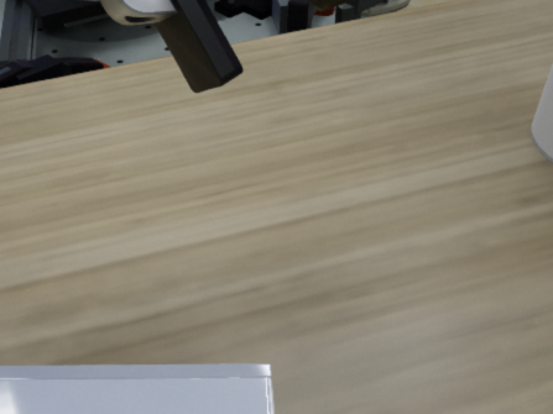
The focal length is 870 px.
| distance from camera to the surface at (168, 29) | 0.235m |
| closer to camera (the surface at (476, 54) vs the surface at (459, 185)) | The surface at (459, 185) |
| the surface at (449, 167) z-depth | 0.444m |
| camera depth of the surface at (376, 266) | 0.388m |
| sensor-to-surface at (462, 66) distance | 0.518m |
